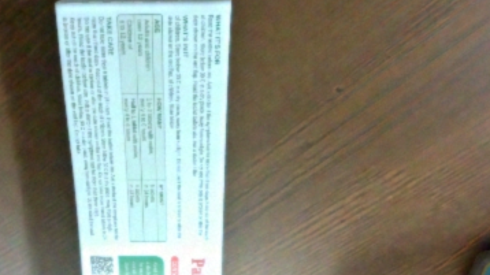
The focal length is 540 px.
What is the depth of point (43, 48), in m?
0.187
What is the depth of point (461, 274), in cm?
21.9
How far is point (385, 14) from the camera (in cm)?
17.8
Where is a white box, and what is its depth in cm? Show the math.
Pixel: (130, 54)
Edges: (71, 158), (224, 158)
Span in the image = 224 - 71 = 153 px
Real span: about 5.0 cm
Depth = focal length * real span / span in the image = 540 * 5.0 / 153 = 17.6 cm
